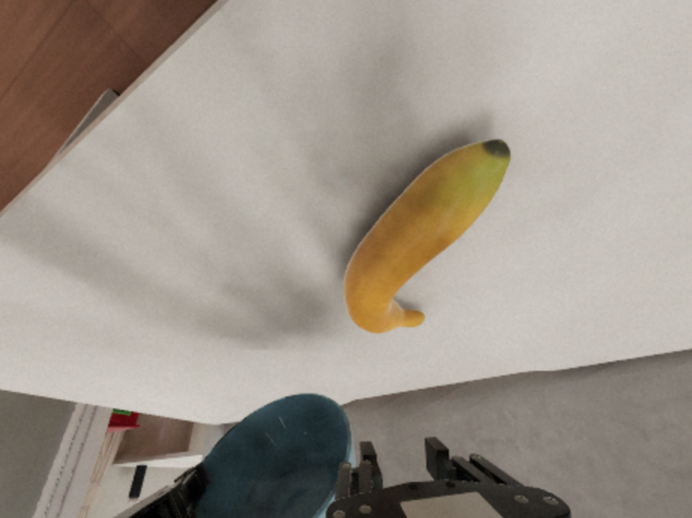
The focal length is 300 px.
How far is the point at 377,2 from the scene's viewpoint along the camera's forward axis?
12.4cm

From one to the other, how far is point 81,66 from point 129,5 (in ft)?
0.686

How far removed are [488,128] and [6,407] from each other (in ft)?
4.931

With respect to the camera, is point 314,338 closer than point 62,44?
Yes

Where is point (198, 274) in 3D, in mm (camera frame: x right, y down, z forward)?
(-122, 16, 234)

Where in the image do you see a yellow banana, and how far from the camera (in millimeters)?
(431, 224), 160 millimeters

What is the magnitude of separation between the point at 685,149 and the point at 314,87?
0.204 m

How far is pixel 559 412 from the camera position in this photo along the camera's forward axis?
471mm

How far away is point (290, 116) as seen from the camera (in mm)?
151

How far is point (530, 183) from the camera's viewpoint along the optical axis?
195 millimetres

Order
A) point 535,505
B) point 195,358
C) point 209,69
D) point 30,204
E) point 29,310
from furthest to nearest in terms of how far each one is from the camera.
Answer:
point 195,358, point 29,310, point 30,204, point 209,69, point 535,505

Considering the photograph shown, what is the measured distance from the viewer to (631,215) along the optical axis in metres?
0.223

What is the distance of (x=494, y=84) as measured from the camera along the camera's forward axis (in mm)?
150

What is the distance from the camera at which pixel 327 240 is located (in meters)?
0.217

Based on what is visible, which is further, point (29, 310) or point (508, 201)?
point (29, 310)

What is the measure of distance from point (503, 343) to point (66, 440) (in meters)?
1.467

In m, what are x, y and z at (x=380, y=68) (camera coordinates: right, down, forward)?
(0.013, -0.078, 0.140)

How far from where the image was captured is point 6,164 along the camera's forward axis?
91.4cm
